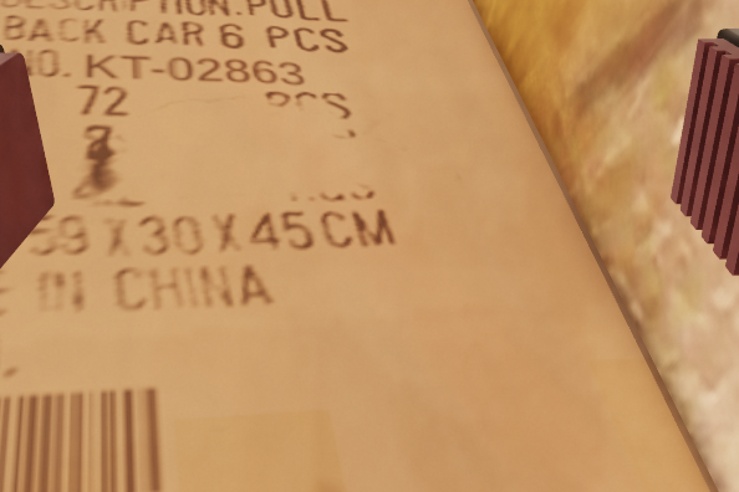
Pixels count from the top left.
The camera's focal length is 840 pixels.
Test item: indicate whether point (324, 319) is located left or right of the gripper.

I'm going with left.

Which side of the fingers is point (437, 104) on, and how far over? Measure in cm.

Close to 3.3 centimeters to the right.

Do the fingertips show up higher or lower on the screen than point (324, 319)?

The fingertips are higher in the photo.

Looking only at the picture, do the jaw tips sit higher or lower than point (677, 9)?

In the picture, the jaw tips appear lower than point (677, 9).

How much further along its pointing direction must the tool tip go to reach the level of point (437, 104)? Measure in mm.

259 millimeters in the pointing direction.

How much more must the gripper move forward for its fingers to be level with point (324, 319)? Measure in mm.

About 126 millimeters along the axis.

